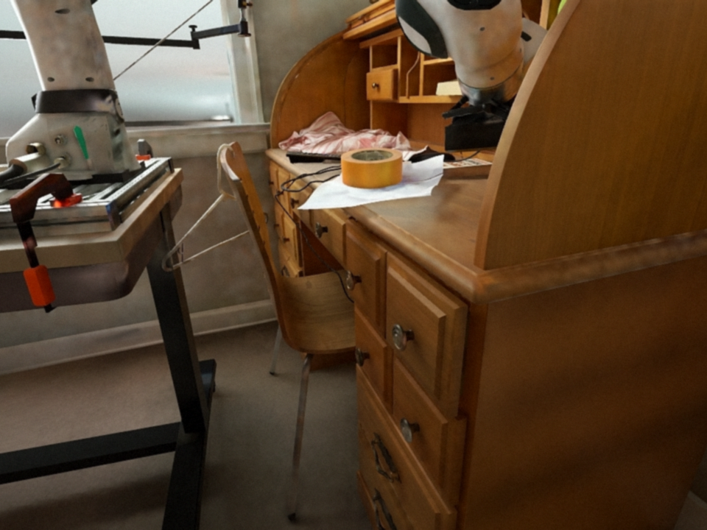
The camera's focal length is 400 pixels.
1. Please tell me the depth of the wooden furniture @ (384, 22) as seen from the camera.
43.3 inches
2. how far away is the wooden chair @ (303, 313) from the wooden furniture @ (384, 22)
32.3 inches
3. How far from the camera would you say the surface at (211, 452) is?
43.5 inches
